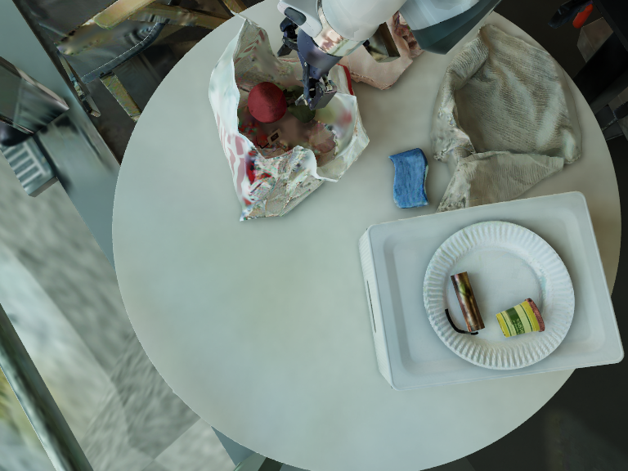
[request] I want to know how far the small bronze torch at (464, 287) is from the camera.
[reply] 720 millimeters
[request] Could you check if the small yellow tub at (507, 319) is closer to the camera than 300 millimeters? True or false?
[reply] false
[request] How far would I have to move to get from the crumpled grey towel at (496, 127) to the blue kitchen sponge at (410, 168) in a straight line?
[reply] 187 millimeters
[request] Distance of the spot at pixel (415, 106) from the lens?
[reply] 957 millimeters
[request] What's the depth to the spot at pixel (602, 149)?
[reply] 906 millimeters
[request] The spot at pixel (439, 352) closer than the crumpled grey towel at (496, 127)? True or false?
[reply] true
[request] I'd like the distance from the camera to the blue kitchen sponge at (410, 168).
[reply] 919 millimeters
